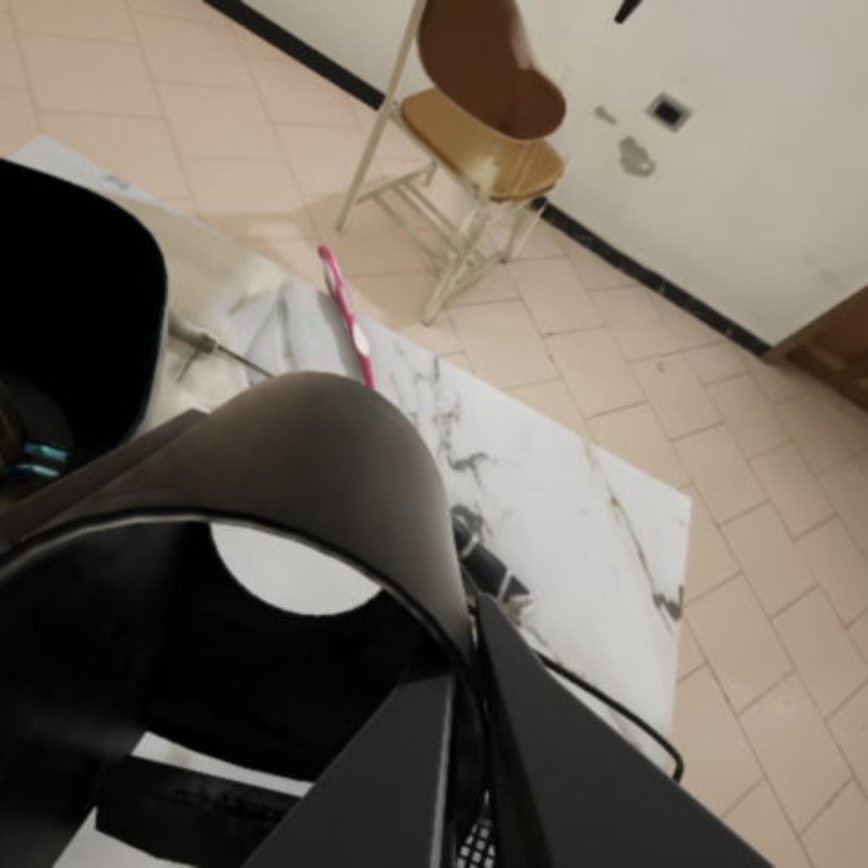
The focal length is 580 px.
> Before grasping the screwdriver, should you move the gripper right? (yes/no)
No
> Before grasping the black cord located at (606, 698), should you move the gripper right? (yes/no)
Yes
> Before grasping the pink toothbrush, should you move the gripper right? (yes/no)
No
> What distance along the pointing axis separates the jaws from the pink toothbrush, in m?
0.375m more.
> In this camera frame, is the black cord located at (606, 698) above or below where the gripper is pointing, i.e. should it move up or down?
Shift down, then it points at the black cord located at (606, 698).
